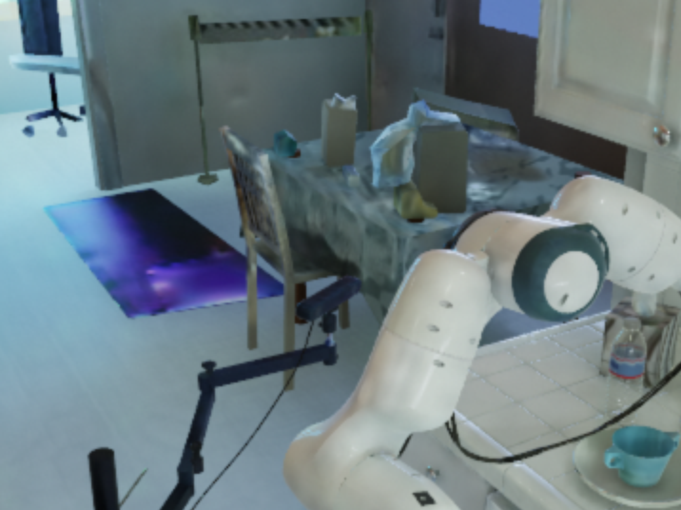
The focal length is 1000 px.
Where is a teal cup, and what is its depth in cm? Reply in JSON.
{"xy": [632, 463], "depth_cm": 157.8}
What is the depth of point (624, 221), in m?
1.139
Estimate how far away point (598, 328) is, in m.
2.142
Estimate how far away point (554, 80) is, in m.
1.821
